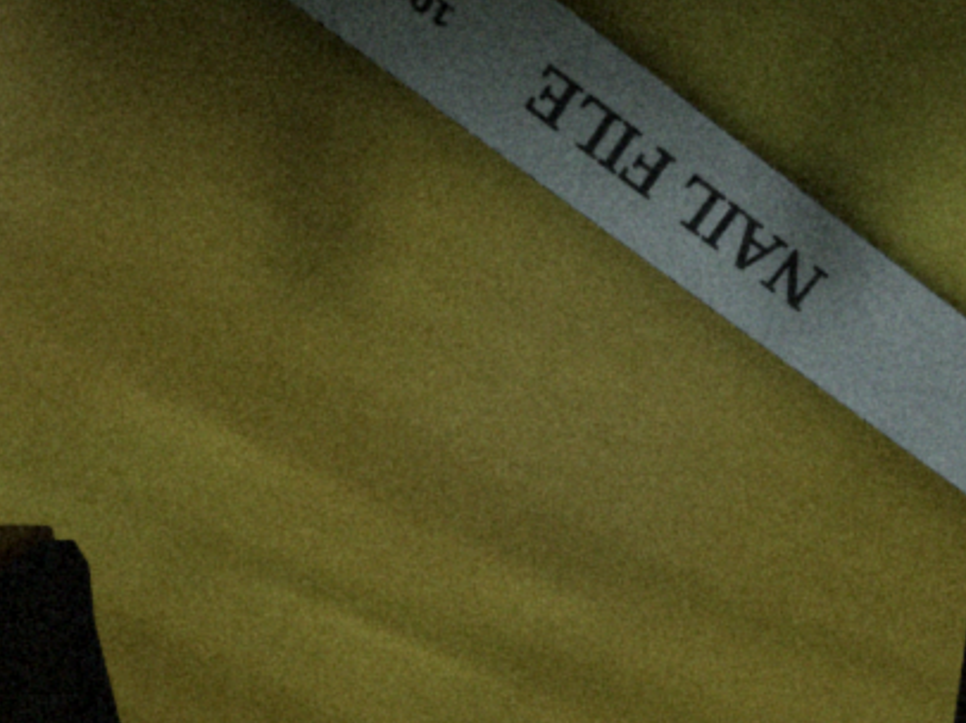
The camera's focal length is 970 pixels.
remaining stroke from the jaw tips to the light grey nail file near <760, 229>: 7.4 centimetres
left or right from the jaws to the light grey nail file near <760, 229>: right
